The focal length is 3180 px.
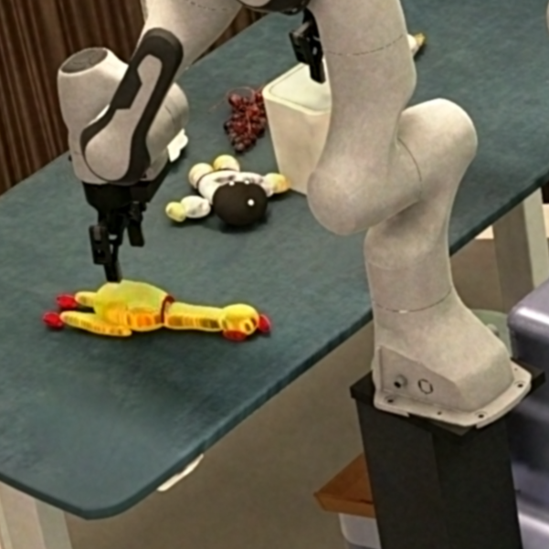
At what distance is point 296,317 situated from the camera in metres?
4.50

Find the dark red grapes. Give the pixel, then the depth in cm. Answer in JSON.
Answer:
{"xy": [257, 119], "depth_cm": 492.4}

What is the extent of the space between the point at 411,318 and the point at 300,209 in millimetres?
570

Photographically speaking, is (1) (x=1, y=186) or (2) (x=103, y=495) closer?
(2) (x=103, y=495)

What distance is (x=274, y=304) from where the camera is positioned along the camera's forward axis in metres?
4.53

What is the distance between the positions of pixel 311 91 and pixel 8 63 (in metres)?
0.57

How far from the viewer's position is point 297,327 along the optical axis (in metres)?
4.48

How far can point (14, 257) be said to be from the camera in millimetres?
4746

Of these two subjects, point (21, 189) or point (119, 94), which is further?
point (21, 189)

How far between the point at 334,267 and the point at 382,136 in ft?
1.88

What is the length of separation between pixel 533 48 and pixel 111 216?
36.52 inches

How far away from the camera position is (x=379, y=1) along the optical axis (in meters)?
3.98

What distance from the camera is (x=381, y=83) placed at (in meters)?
4.02

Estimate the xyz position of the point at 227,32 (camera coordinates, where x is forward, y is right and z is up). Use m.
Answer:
(5.364, -0.079, 0.409)

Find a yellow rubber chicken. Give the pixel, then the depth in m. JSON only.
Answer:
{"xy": [140, 304], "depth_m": 4.496}

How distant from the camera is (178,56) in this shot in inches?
162.02

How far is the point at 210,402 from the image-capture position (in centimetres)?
435.8

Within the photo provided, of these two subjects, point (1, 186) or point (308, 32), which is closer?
point (308, 32)

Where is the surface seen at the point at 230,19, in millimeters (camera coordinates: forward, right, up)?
(4134, -57, 332)
